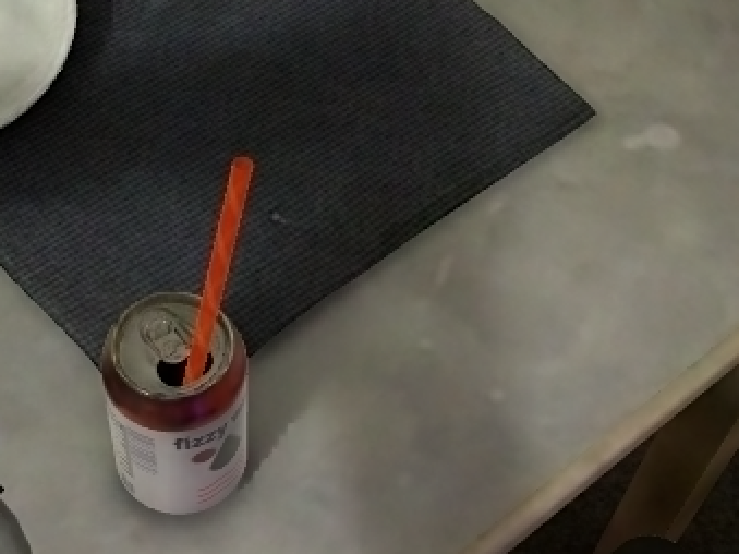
viewer distance to the red straw at (x=203, y=334): 0.650m.
the point at (x=25, y=53) to the drink can at (x=166, y=432) dist: 0.316m.
nearer item, the drink can at (x=166, y=432) vs the point at (x=434, y=323): The drink can at (x=166, y=432).
real distance the red straw at (x=203, y=334) to the point at (x=362, y=193): 0.230m.
the point at (x=589, y=267) z-depth: 0.844m.
estimated depth of the point at (x=7, y=404): 0.774m.
the point at (x=635, y=103) z-depth: 0.908m.
the point at (x=25, y=53) depth estimate: 0.879m.
